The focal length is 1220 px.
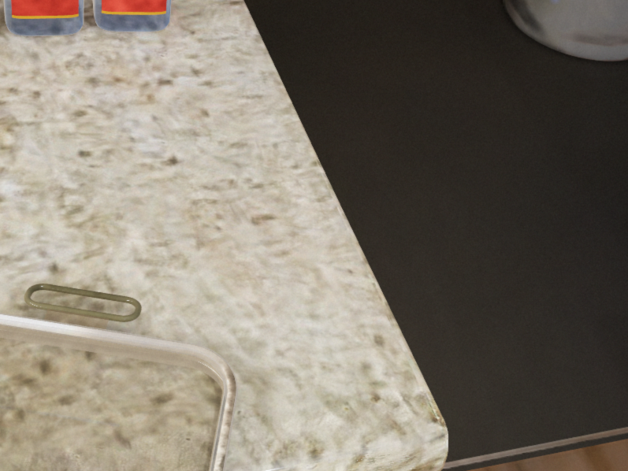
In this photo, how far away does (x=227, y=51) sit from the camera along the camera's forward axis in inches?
35.65

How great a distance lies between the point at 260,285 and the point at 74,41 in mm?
268

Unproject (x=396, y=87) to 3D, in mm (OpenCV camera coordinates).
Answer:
(158, -283, 2327)

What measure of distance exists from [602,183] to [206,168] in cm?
151.3

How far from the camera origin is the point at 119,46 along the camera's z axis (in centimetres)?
89.2

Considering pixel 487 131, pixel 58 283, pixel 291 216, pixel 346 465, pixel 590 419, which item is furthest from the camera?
pixel 487 131

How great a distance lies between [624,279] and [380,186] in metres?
0.436

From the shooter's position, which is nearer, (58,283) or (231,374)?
(231,374)

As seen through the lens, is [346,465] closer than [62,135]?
Yes

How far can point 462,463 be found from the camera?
5.647 ft

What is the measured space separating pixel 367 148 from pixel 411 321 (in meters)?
0.409

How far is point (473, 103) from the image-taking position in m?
2.322

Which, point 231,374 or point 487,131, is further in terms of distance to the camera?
point 487,131

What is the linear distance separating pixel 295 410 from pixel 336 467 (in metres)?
0.039

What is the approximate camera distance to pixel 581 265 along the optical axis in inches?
80.45

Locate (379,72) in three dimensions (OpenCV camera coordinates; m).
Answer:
(0.126, -0.313, 2.352)

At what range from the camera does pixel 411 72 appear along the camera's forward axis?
236.6cm

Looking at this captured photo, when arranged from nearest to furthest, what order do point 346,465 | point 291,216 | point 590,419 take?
point 346,465
point 291,216
point 590,419

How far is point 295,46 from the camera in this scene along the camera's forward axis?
7.801 ft

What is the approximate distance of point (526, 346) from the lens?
1.899 metres

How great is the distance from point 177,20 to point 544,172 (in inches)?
54.30

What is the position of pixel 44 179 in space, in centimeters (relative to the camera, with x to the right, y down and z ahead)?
(-17.3, -3.6, 78.2)

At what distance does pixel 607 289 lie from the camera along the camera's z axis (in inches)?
79.20
